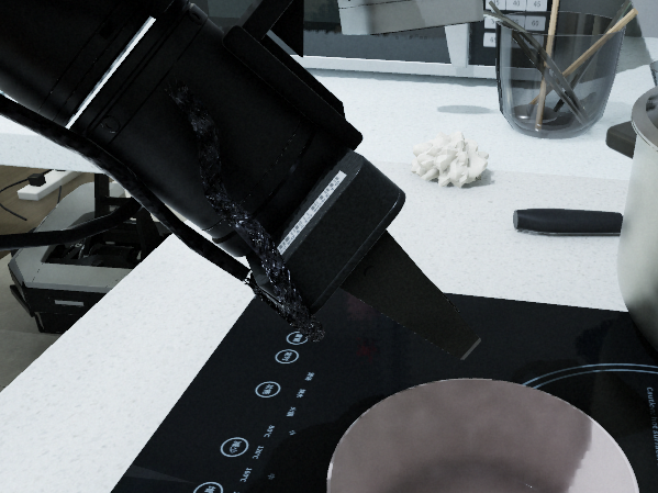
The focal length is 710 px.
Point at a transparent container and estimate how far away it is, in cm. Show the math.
Position in the image: (561, 75)
Edge pixels: (496, 75), (616, 75)
Size in pixels = 616 − 496 = 120 px
True size ≈ 12.1 cm
Distance = focal length × true size ÷ size in pixels = 710 × 12.1 ÷ 120 = 71.6 cm
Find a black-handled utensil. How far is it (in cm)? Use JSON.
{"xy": [612, 220], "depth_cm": 55.2}
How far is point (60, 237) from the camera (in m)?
0.231
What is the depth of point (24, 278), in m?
1.628
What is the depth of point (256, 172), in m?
0.221
